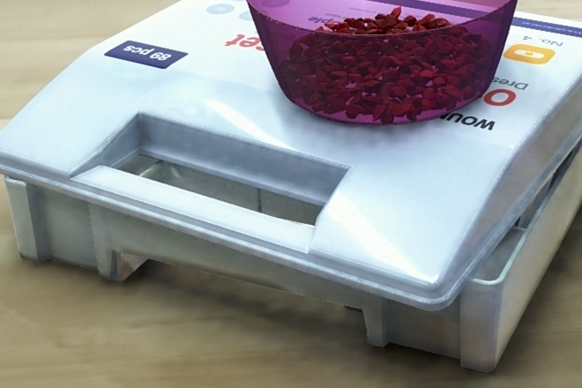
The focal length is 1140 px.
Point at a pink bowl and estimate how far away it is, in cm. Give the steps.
Position in the image: (391, 66)
Edge pixels: (255, 28), (509, 28)
Size in the image = 509 − 255 = 254 px
Actual size ≈ 10.3 cm
Distance from the camera = focal length × actual size / size in the image = 1140 × 10.3 / 254 = 46.2 cm
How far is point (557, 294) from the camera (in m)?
0.477
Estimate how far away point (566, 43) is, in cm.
53.0
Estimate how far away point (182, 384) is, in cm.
42.2
